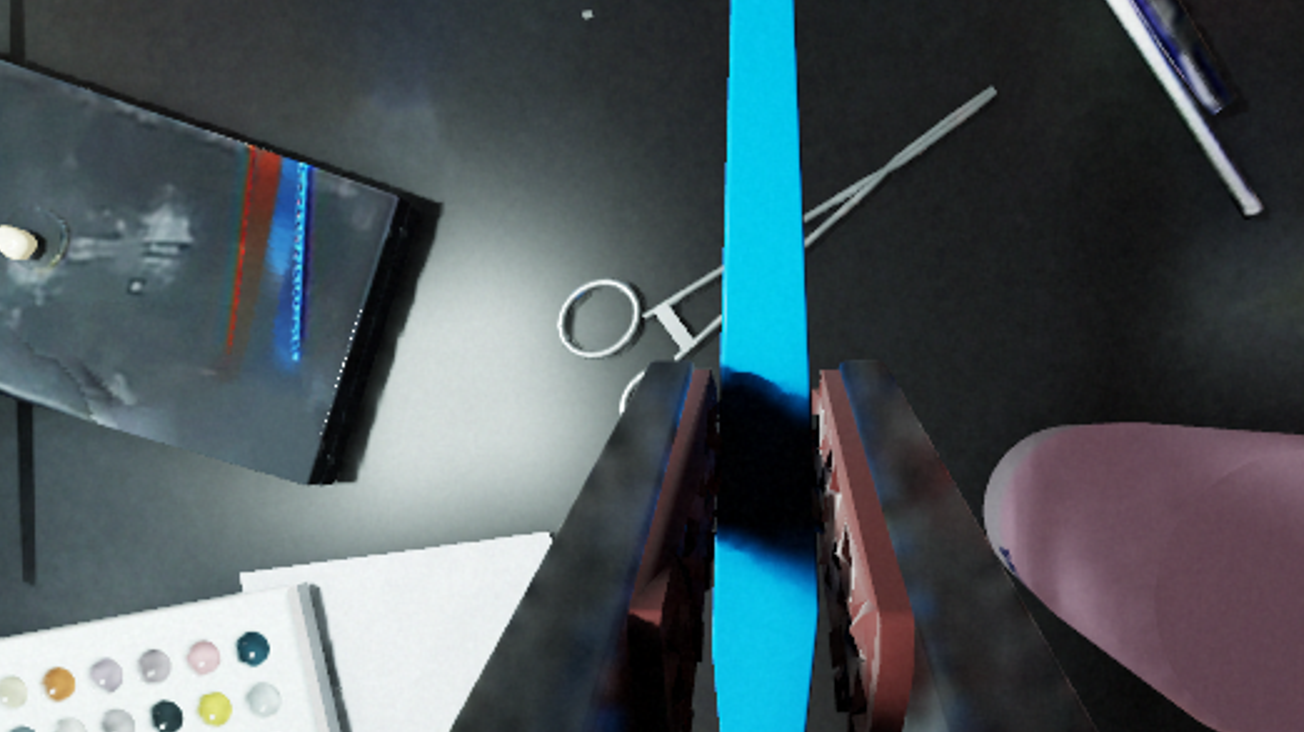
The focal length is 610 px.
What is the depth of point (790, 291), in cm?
7.3
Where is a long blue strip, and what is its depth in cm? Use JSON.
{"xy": [758, 473], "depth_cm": 7.4}
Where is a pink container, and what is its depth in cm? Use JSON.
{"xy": [1260, 593], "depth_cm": 9.0}
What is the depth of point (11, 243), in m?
0.152
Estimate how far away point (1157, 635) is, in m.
0.091
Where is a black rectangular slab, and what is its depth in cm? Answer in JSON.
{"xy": [208, 256], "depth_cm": 15.6}
